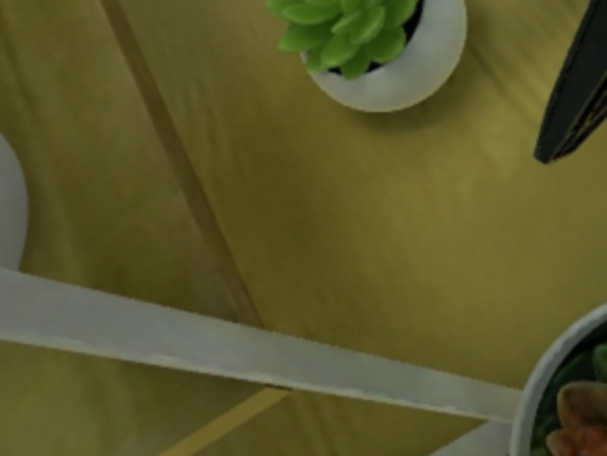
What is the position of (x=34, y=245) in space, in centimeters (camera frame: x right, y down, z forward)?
(-6.6, 0.4, 25.3)

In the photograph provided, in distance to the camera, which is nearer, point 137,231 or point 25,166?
point 137,231

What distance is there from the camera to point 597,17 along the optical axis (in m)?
0.187

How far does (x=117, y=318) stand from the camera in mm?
175

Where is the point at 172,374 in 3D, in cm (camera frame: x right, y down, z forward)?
(-2.8, 3.2, 22.4)

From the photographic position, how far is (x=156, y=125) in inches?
9.64

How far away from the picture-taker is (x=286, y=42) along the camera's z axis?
35.1 cm

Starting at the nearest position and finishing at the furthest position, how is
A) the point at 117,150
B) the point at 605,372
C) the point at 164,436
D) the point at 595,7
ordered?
the point at 595,7 < the point at 164,436 < the point at 117,150 < the point at 605,372

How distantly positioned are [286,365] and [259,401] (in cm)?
1.0

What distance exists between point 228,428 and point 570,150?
0.096 meters

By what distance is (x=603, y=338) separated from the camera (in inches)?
11.03

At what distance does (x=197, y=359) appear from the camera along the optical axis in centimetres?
18.8

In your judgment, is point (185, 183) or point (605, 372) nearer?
point (185, 183)

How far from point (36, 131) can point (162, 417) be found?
86mm

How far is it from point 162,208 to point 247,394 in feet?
0.164

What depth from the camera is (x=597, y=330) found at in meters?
0.282

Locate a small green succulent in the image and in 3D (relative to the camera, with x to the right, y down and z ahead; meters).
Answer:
(400, 36), at (0.033, -0.064, 0.340)

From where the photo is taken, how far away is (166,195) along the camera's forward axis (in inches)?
9.31
